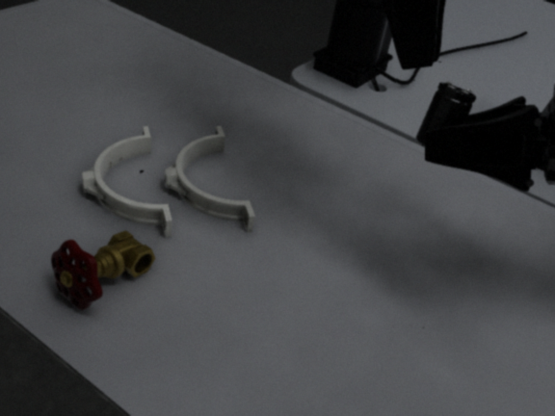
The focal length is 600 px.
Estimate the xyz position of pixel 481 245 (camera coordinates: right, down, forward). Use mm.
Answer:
(195, 36, 567)

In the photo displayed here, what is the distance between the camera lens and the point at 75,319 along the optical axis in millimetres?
439

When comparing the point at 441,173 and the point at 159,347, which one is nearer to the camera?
the point at 159,347

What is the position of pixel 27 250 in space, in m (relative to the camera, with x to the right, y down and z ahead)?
(-0.201, 0.035, 0.485)

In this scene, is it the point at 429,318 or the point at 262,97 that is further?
the point at 262,97

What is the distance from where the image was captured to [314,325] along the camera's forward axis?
464mm

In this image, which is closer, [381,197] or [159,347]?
[159,347]

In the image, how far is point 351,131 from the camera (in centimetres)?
69.7

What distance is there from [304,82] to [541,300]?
0.420 metres

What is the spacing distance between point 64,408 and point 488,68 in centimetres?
82.4

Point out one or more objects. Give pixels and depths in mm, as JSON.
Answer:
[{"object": "brass gate valve", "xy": [126, 250], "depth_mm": 463}, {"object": "black cylindrical capacitor", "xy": [455, 103], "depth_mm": 411}, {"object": "white pipe clamp", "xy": [198, 202], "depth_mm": 548}]

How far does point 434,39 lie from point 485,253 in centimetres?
24.2

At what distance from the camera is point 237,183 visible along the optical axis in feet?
1.938

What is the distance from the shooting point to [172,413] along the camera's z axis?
39.1cm

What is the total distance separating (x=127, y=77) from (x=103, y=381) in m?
0.427

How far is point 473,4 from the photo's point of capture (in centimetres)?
114.3

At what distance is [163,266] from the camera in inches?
19.34

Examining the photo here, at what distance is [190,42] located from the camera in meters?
0.820
